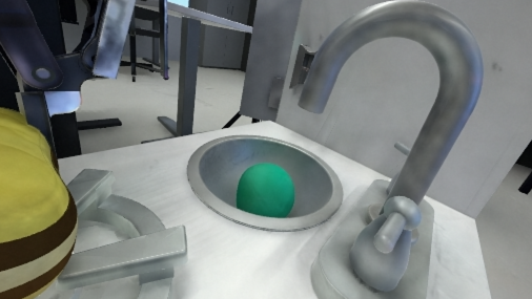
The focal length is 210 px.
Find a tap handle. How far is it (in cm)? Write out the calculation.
Location: (384, 273)
Edge pixels: (366, 283), (408, 198)
Size in pixels = √((408 - 366)² + (283 - 198)²) = 95 px
True size ≈ 5.2 cm
Depth = focal length × true size / size in pixels = 210 × 5.2 / 95 = 11.5 cm
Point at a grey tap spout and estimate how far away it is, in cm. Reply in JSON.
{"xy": [361, 29], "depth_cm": 11.9}
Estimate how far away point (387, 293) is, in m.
0.113
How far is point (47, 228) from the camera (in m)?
0.060
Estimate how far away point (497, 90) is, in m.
0.200
